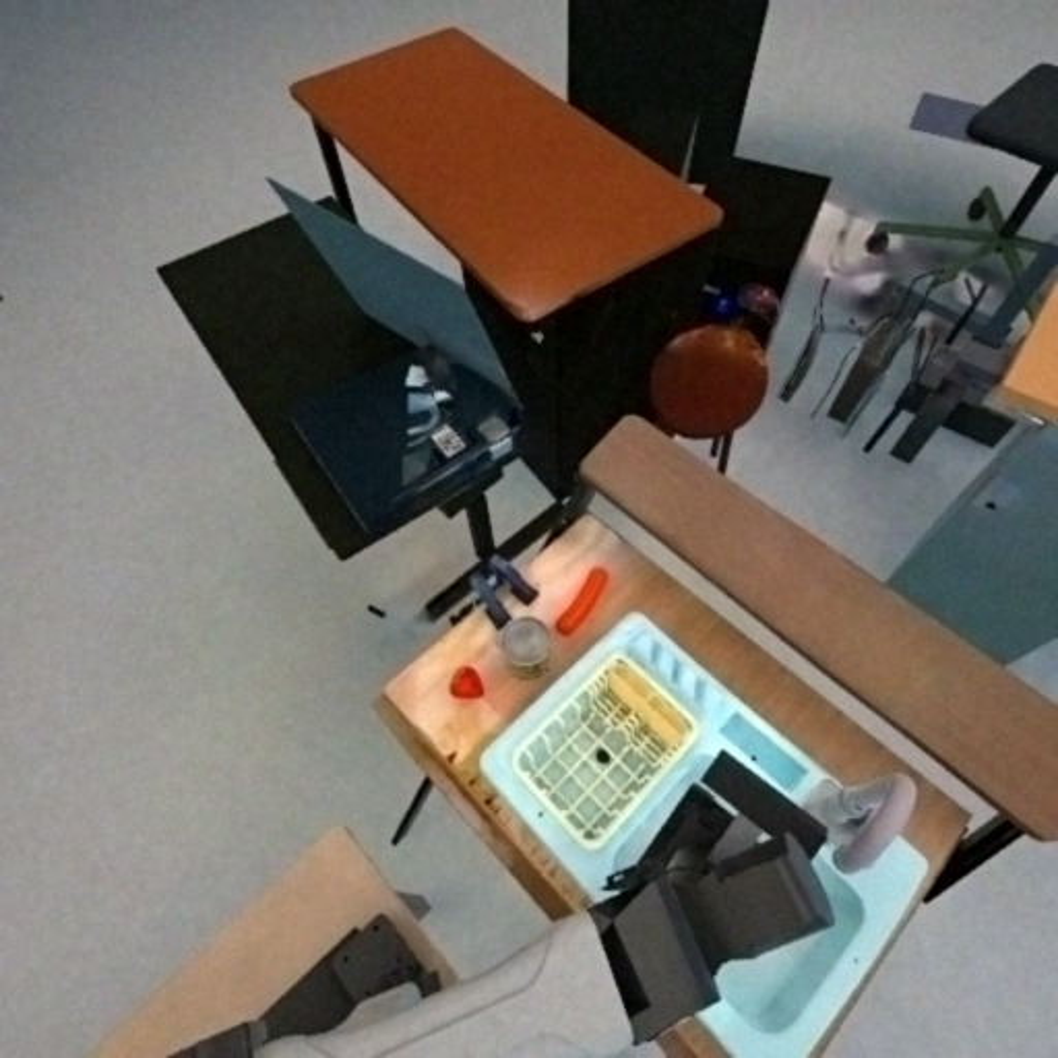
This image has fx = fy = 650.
What is the width of the yellow dish rack near (639, 699) in cm? Answer in a sentence.
Edge to edge, the yellow dish rack near (639, 699) spans 18.1 centimetres.

closest to cam between the orange red toy sausage near (596, 587) and the stool near (705, 389)? Answer in a sentence.
Looking at the orange red toy sausage near (596, 587) and the stool near (705, 389), what sits nearer the lens is the orange red toy sausage.

What is the true 3D distance from the stool near (705, 389) to the gray faucet spout near (891, 821) in cm? Answer in a sentence.
From the stool near (705, 389) to the gray faucet spout near (891, 821) it is 111.6 centimetres.

